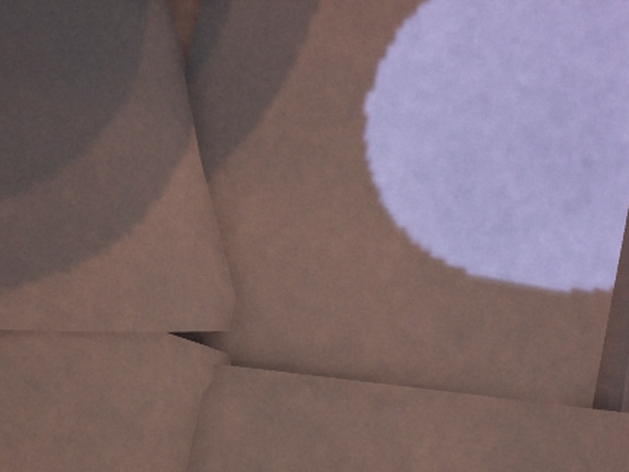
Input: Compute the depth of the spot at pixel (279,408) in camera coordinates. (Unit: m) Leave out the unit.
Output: 0.601
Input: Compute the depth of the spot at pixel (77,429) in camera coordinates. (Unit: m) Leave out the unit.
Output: 0.586
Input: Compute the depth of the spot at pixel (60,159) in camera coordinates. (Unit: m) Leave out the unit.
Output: 0.599
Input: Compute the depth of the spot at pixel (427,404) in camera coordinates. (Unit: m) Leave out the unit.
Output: 0.603
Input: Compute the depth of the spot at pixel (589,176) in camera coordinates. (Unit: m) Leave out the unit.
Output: 0.614
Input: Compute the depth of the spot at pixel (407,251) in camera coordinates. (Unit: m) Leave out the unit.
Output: 0.612
